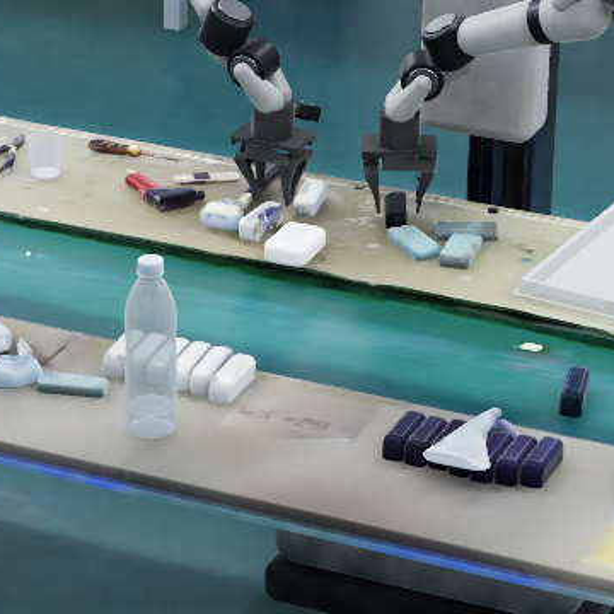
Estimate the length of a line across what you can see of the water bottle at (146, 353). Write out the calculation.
Physical size ≈ 6.0 cm
Edge pixels: (124, 353), (175, 353)
Apparent size = 175 - 124 = 51 px
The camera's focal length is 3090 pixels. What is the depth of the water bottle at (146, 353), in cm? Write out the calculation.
Depth = focal length × physical size / apparent size = 3090 × 6.0 / 51 = 363.5 cm
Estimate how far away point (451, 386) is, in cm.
383.9
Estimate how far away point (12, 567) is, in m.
4.836
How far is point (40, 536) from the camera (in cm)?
492.3
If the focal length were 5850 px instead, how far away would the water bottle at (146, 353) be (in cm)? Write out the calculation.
Depth = focal length × physical size / apparent size = 5850 × 6.0 / 51 = 688.2 cm
